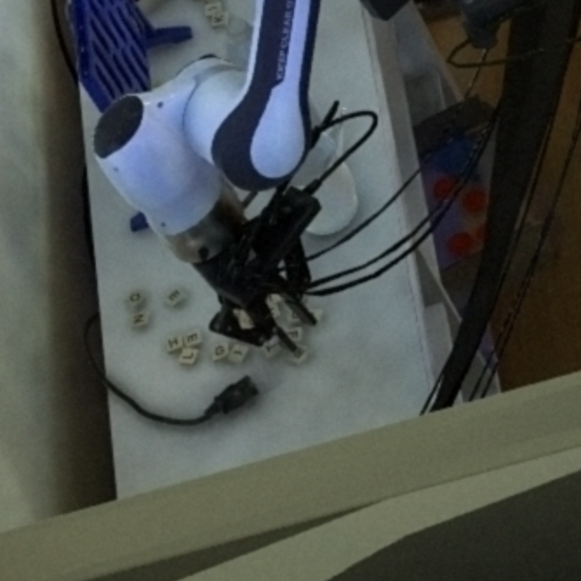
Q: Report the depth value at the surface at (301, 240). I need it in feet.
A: 11.4 ft.
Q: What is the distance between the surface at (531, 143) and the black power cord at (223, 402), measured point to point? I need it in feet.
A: 1.5 ft.
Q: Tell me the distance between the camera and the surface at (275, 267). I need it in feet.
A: 10.5 ft.
